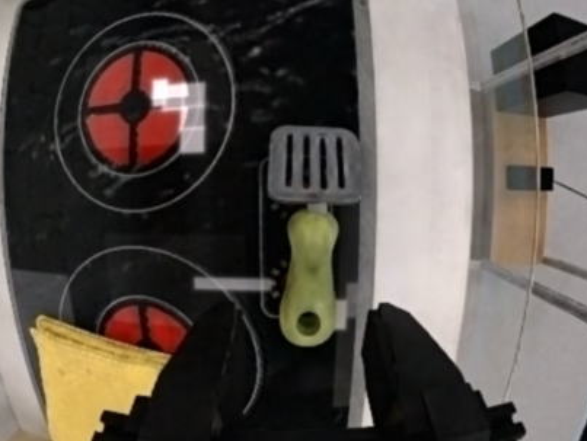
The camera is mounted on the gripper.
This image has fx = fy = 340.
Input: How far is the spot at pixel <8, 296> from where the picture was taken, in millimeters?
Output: 147 mm
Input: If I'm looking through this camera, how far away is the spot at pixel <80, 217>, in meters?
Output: 0.138 m
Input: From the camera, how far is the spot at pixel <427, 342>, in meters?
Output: 0.079 m
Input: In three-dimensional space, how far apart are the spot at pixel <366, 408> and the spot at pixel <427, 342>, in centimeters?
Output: 9.8 cm
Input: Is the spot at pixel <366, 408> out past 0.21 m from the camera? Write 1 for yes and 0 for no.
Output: 0
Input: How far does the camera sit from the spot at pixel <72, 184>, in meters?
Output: 0.136 m
